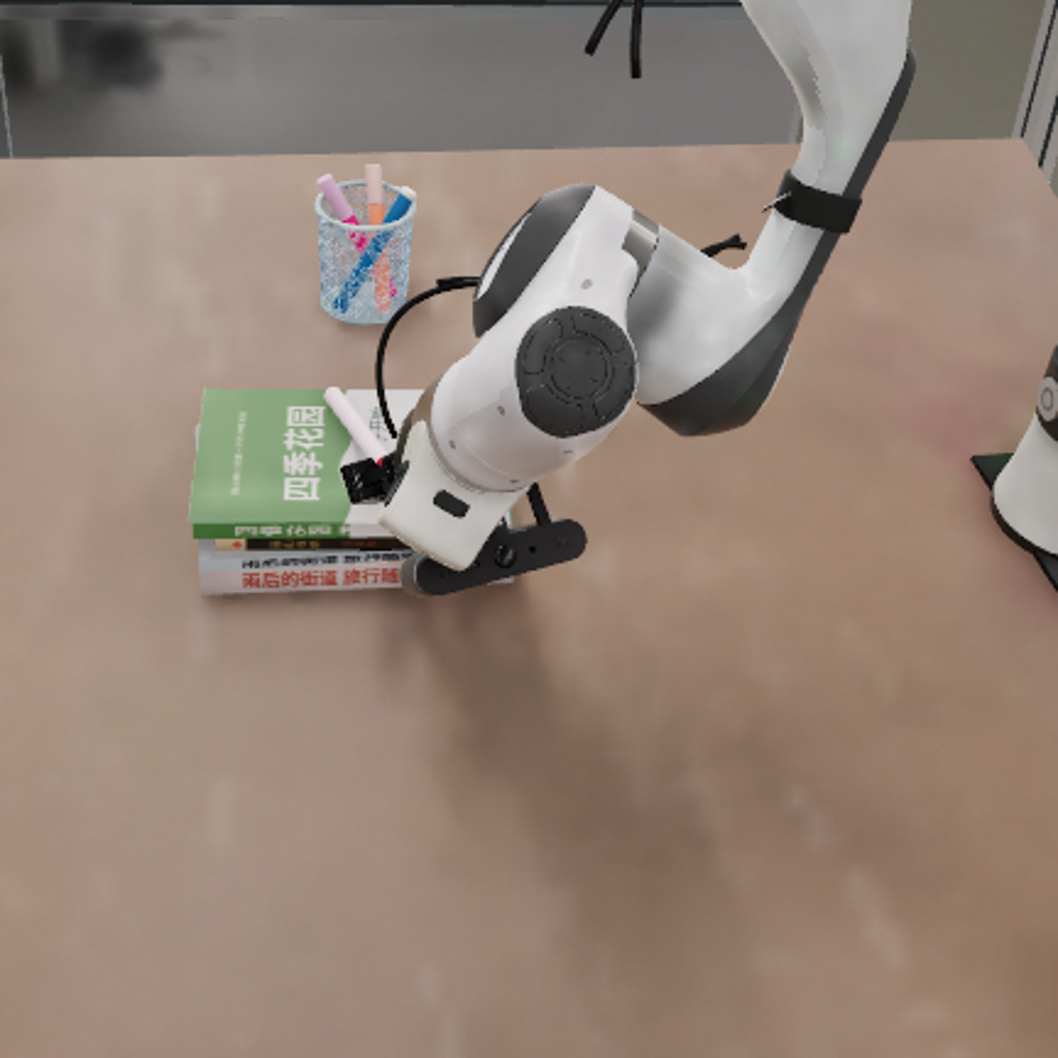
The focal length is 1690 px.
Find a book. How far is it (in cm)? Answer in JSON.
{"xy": [263, 559], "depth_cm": 123.8}
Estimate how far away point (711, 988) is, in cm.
100.7
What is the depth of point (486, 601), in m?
1.266
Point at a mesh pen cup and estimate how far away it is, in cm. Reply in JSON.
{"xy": [363, 314], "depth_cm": 156.7}
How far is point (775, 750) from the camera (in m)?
1.162
